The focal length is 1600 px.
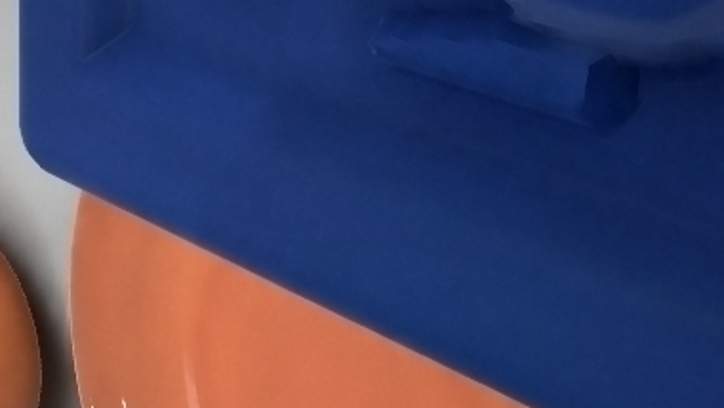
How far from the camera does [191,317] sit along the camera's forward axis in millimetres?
217

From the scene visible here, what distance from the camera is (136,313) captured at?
22.6cm

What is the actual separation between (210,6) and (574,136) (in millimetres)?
15

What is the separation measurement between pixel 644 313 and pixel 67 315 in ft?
0.73

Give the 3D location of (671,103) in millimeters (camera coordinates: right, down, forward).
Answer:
(7, -2, 39)

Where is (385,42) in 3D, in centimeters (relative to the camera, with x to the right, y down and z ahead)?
(0.1, -0.4, 4.4)

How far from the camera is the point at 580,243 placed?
41mm

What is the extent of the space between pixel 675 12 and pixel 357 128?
0.040 ft

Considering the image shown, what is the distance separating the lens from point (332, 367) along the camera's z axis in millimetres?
197

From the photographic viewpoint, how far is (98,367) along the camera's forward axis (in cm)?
23.0

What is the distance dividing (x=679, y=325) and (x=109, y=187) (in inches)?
0.91

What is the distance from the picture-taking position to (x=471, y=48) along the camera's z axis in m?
0.04

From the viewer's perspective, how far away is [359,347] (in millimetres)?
192

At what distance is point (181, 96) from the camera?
0.05m

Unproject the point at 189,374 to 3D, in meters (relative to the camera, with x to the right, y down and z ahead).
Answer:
(-0.024, 0.024, 0.221)

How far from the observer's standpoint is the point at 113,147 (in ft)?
0.18
